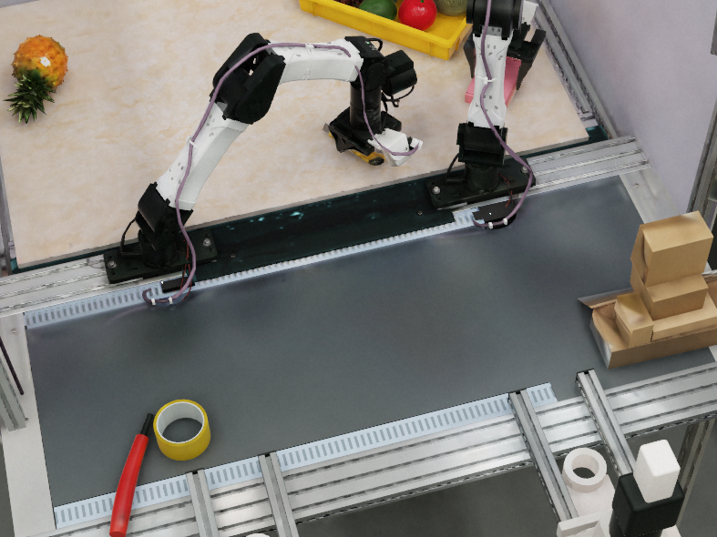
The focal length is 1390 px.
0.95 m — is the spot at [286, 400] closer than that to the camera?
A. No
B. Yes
A.
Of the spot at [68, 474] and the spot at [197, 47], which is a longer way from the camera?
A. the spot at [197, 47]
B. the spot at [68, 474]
A.
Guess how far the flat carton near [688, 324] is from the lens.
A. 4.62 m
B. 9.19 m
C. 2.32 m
C.
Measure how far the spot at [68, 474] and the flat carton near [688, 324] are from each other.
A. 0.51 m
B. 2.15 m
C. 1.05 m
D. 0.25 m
C.
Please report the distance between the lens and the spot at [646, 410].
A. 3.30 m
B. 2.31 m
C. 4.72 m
B.
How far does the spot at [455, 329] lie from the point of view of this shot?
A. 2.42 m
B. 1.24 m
A.
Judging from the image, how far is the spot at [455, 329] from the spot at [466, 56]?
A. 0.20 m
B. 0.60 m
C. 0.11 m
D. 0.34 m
B.
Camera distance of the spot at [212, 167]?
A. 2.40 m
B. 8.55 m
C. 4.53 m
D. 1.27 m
A.
